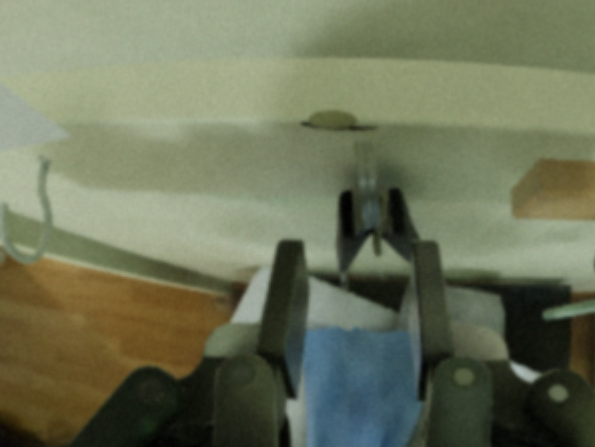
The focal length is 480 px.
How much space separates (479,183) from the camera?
186 mm

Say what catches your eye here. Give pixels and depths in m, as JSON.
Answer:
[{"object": "blue cloth", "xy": [371, 369], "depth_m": 0.675}]

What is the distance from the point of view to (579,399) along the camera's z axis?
0.076 m

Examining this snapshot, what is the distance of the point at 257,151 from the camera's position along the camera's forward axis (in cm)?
17.2

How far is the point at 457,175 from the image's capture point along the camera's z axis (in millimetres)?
178

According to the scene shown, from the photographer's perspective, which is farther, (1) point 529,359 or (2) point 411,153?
(1) point 529,359

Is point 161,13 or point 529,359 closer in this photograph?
point 161,13

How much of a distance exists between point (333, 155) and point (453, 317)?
54.9 cm

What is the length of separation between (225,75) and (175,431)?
108 mm

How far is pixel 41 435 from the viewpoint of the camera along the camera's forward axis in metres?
1.384

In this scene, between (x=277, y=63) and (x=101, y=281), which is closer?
(x=277, y=63)

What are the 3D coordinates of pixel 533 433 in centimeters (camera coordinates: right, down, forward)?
(4.5, 4.3, 8.0)

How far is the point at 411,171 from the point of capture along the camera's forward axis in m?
0.179

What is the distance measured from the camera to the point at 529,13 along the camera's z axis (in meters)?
0.107

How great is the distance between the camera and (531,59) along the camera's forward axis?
129 millimetres

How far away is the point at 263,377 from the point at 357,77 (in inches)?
3.73

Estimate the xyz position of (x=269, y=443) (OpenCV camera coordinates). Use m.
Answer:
(-0.006, 0.040, 0.081)

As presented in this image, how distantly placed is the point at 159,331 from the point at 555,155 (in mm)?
1380
